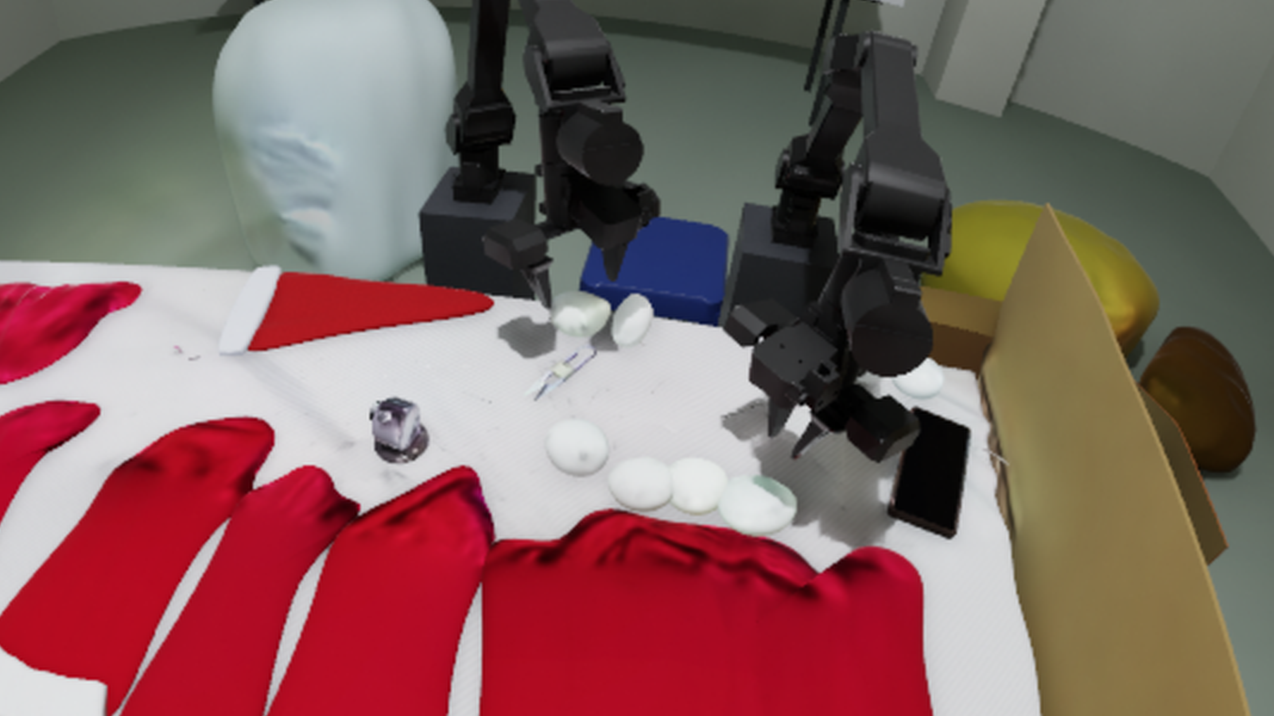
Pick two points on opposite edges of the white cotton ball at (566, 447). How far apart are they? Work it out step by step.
Physical size ≈ 5.9 cm
Edge pixels: (544, 447), (607, 447)
Apparent size = 607 - 544 = 63 px
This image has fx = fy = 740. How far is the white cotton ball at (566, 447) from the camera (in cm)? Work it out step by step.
Distance from the camera = focal length * physical size / apparent size = 740 * 5.9 / 63 = 69.3 cm
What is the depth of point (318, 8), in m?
1.276
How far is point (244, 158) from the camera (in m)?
1.386
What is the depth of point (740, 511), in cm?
65.8
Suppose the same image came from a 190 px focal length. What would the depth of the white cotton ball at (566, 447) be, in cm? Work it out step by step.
Distance from the camera = focal length * physical size / apparent size = 190 * 5.9 / 63 = 17.8 cm
